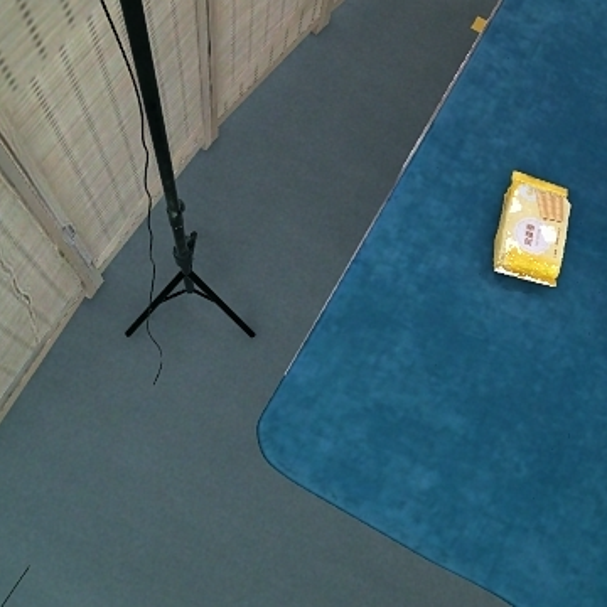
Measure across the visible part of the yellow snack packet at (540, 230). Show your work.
Real span ≈ 9.1 cm
Endpoints: (499, 221), (566, 236)
Apparent span = √((566 − 499)² + (236 − 221)²) = 69 px
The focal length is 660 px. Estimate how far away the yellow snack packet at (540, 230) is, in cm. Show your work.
Distance = focal length × real span ÷ apparent span = 660 × 9.1 ÷ 69 = 87.0 cm
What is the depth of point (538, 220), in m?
0.89
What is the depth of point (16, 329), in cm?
126.8
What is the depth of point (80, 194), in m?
1.21
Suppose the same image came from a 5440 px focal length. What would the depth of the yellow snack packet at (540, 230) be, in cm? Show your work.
Distance = focal length × real span ÷ apparent span = 5440 × 9.1 ÷ 69 = 717.4 cm
